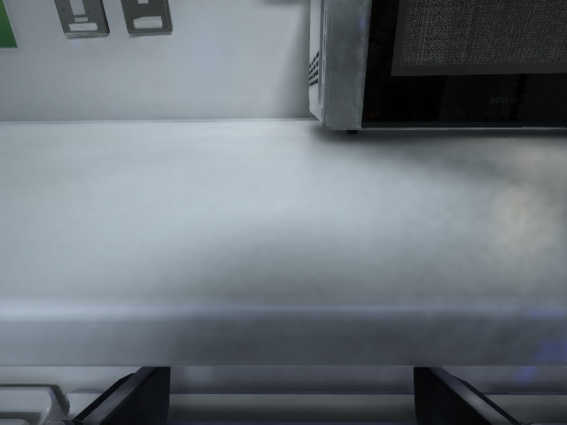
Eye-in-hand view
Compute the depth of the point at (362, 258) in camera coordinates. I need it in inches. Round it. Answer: 4 inches.
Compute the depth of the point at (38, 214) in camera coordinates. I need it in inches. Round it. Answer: 5 inches.
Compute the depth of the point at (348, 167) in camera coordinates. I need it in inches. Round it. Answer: 8 inches.
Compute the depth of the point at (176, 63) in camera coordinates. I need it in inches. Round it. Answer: 22 inches.
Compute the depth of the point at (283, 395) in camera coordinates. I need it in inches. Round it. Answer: 5 inches.
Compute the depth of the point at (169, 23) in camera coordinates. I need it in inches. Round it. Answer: 21 inches.
